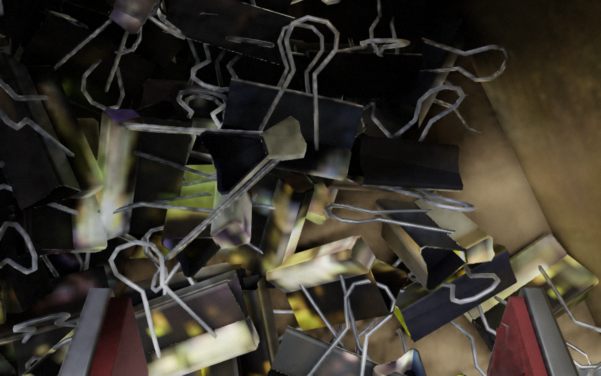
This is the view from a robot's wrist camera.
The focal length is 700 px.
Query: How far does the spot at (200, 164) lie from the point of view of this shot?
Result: approximately 24.4 cm
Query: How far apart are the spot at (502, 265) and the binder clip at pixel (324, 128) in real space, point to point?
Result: approximately 7.7 cm
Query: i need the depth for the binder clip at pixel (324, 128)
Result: approximately 21.6 cm
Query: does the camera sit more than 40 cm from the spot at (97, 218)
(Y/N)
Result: N
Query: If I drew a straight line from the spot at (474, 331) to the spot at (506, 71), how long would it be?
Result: approximately 9.2 cm
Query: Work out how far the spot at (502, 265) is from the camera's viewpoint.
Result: approximately 23.4 cm
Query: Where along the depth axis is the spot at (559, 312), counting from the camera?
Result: approximately 24.4 cm
